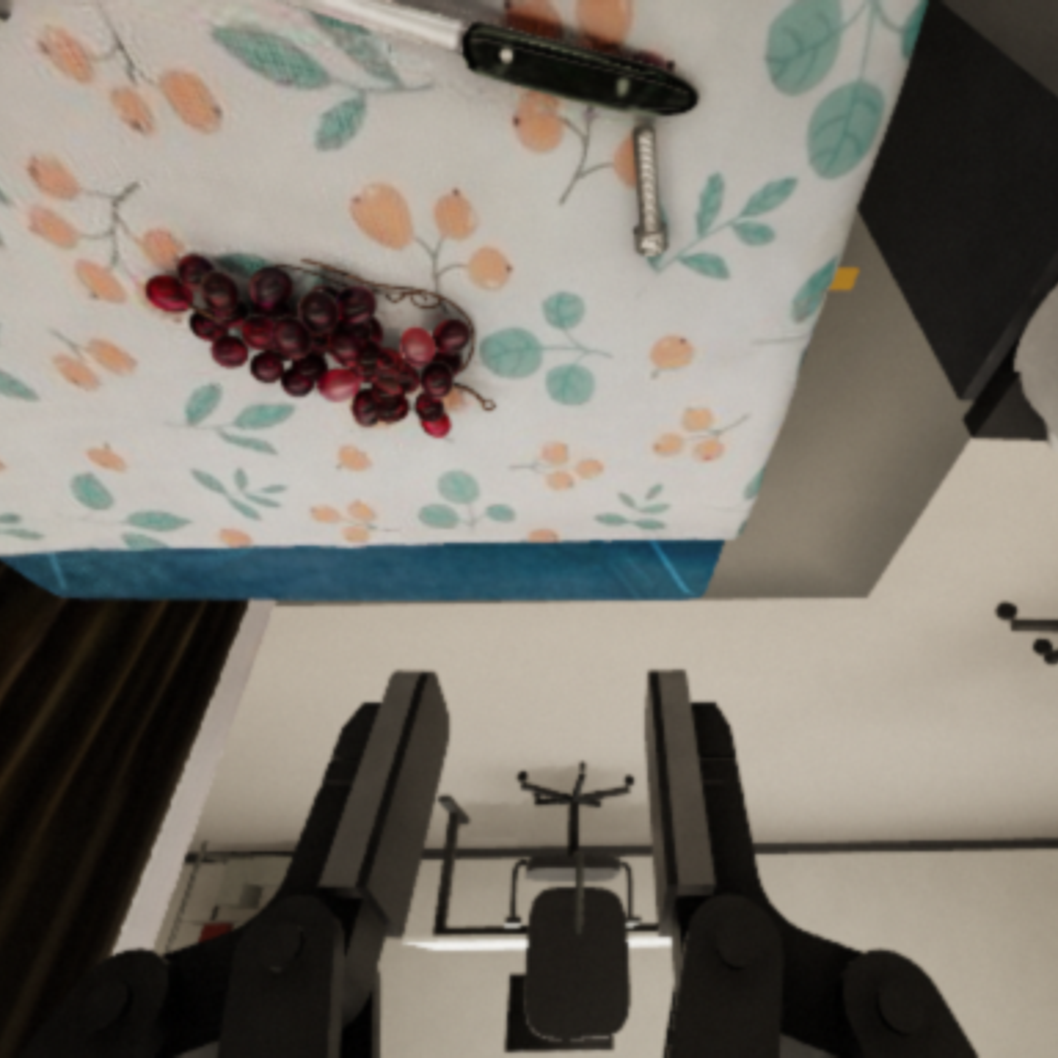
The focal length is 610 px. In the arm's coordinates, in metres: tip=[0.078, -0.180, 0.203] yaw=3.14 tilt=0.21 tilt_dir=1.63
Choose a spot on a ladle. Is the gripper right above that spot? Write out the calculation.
Ladle: pixel (593, 84)
Where the gripper would land: (571, 157)
Offset right in the picture ≈ 0.010 m
Offset up in the picture ≈ 0.030 m
Picture right, in the arm's axes = (cos(yaw), sin(yaw)) = (cos(3.14), sin(3.14)) = (-1.000, 0.002)
Picture up, in the arm's axes = (-sin(yaw), cos(yaw)) = (-0.002, -1.000)
Move = offset right × picture right + offset up × picture up = 0.010 × (-1.000, 0.002) + 0.030 × (-0.002, -1.000) = (-0.010, -0.030) m
New position = tip + move = (0.078, -0.180) + (-0.010, -0.030) = (0.068, -0.210) m
Distance to move = √((-0.010)² + (-0.030)²) = 0.032 m
Lined up (within 0.02 m)? 0.032 ≥ 0.02, so no
